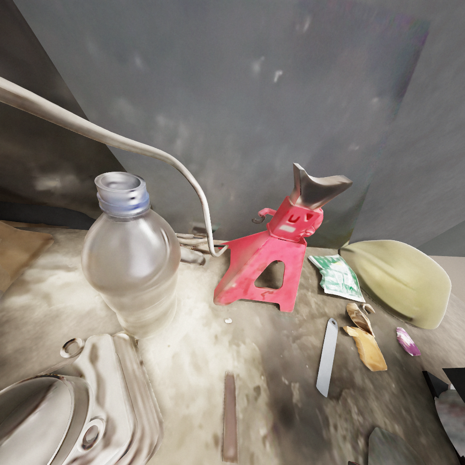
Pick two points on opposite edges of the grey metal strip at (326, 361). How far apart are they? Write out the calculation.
Actual span ≈ 16.3 cm
Opposite edges: (321, 393), (334, 319)
Span in pixels = √((334 - 321)² + (393 - 319)²) = 75 px
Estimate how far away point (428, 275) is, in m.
0.43
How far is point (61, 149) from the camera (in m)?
0.15
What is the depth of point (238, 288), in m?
0.31
